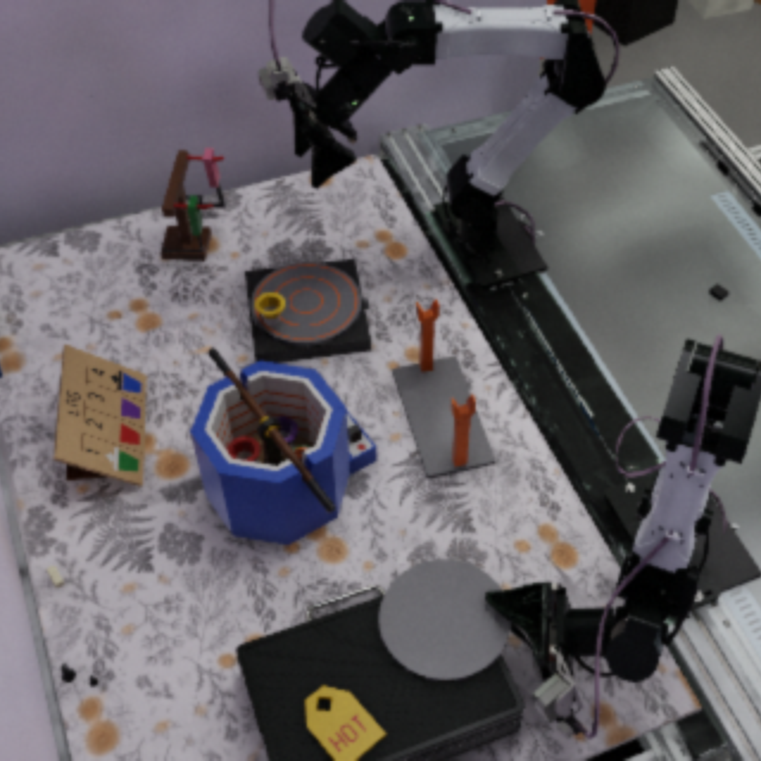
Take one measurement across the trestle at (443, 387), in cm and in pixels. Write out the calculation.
True size ~ 10.2 cm
Endpoints: (402, 401), (466, 380)
Size in the image = sqrt((466 - 402)**2 + (401 - 380)**2) = 67 px
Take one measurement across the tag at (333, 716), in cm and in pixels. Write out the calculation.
True size ~ 9.2 cm
Endpoints: (313, 694), (366, 753)
Size in the image = sqrt((366 - 313)**2 + (753 - 694)**2) = 79 px
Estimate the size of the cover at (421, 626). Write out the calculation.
True size ~ 13.7 cm
Endpoints: (382, 637), (491, 608)
Size in the image = sqrt((491 - 382)**2 + (637 - 608)**2) = 113 px
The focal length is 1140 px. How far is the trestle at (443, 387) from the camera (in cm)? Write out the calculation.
Distance = focal length * true size / size in the image = 1140 * 10.2 / 67 = 173.6 cm
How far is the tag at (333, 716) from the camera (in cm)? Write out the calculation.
Distance = focal length * true size / size in the image = 1140 * 9.2 / 79 = 132.8 cm
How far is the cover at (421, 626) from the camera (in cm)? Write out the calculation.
Distance = focal length * true size / size in the image = 1140 * 13.7 / 113 = 138.2 cm
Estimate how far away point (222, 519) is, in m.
1.532
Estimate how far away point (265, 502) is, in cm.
144.2
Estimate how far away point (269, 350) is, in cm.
169.4
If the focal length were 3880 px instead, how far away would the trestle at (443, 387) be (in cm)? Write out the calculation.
Distance = focal length * true size / size in the image = 3880 * 10.2 / 67 = 590.7 cm
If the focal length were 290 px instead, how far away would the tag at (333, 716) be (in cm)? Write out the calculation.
Distance = focal length * true size / size in the image = 290 * 9.2 / 79 = 33.8 cm
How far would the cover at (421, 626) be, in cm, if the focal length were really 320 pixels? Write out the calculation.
Distance = focal length * true size / size in the image = 320 * 13.7 / 113 = 38.8 cm
